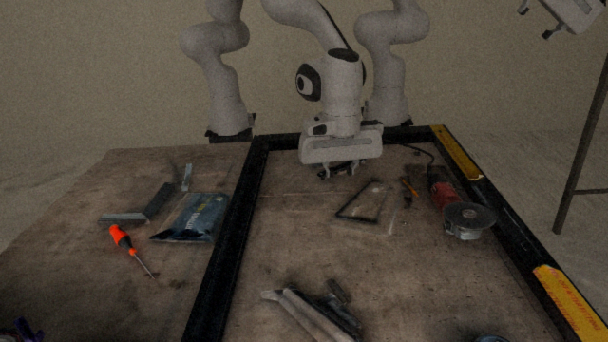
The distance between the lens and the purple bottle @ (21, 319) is forty centimetres.
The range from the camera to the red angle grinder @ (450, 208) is eighty-one centimetres.
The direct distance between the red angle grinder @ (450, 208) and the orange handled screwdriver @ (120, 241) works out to seventy-two centimetres.
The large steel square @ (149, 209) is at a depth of ninety-nine centimetres.
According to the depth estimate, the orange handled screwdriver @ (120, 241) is eighty-five centimetres from the camera.
